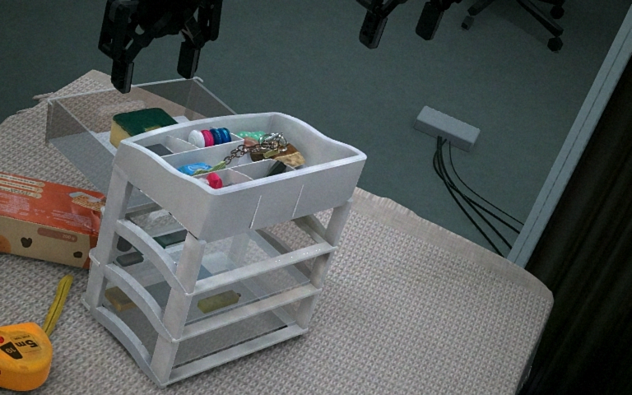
Q: Report the depth value at the yellow tape measure located at (24, 364).
A: 1080mm.
Q: Report the depth value at the spot at pixel (289, 370).
A: 1238mm.
Q: Report the depth value at the white drawer organizer located at (162, 296).
A: 1132mm.
